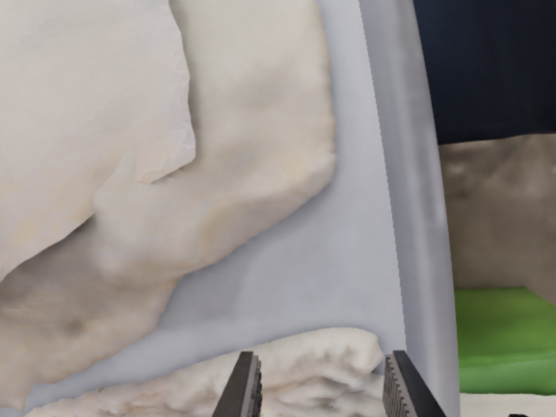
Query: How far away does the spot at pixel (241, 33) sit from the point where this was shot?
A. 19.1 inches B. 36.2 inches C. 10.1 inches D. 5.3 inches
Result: C
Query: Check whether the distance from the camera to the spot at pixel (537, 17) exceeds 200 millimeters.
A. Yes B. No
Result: A
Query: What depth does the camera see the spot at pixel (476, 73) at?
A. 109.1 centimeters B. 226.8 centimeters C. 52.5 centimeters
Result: C
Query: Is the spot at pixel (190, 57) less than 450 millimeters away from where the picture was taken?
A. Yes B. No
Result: A
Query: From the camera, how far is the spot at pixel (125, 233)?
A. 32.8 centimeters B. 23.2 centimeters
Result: B
